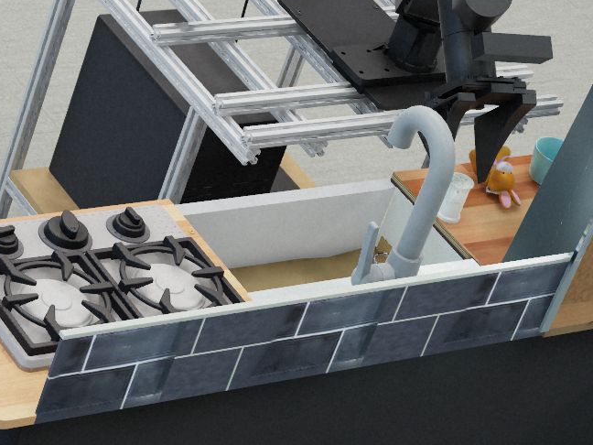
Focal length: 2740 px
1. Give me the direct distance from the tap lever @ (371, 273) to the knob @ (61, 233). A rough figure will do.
about 0.3 meters
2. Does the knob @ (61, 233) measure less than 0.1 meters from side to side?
yep
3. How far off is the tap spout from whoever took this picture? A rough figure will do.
about 2.9 meters
